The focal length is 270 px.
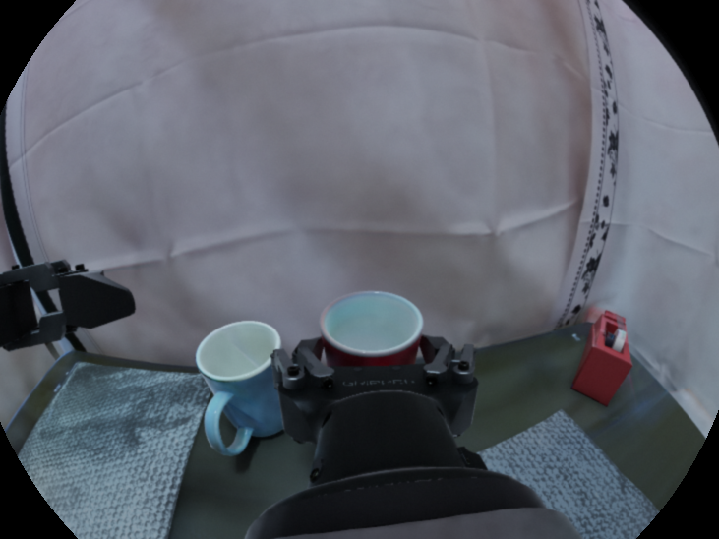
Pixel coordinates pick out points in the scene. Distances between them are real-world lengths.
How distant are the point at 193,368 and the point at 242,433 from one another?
6.30 inches

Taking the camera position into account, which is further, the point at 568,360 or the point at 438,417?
the point at 568,360

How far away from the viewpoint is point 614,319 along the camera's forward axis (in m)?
0.266

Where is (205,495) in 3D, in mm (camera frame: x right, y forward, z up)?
(-138, 150, -203)

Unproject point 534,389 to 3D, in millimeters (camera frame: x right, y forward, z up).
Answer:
(209, 250, -144)

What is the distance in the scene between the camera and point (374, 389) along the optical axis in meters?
0.109

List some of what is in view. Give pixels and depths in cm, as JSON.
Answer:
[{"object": "light blue mug", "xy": [243, 357], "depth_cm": 25.6}, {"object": "red tape dispenser", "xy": [596, 364], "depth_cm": 20.9}]

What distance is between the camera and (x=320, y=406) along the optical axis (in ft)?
0.312

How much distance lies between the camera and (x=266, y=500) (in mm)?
159

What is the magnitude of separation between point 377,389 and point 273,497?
17.3cm

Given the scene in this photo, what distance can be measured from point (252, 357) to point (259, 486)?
0.135 meters

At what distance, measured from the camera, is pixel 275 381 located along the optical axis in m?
0.148

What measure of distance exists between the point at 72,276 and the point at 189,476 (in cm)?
22.8

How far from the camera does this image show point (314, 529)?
25 mm

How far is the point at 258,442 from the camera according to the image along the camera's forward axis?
0.215 metres

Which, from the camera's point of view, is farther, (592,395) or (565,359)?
(565,359)

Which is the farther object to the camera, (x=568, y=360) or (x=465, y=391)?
(x=568, y=360)

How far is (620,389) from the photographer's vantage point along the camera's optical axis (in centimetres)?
20.7
